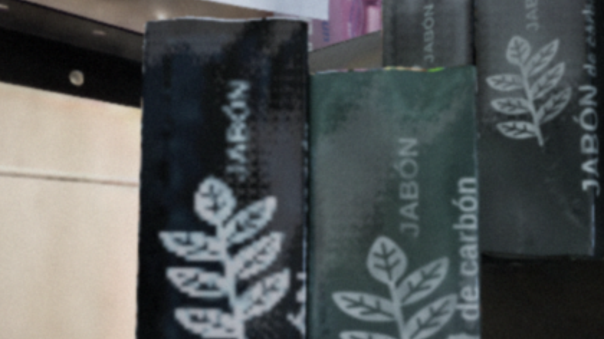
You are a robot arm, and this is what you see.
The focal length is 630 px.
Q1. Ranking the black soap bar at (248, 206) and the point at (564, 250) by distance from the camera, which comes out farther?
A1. the point at (564, 250)

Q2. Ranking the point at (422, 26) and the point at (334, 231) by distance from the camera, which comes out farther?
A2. the point at (422, 26)

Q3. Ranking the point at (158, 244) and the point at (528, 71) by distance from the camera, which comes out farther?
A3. the point at (528, 71)

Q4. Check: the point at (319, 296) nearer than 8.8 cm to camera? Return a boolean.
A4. false

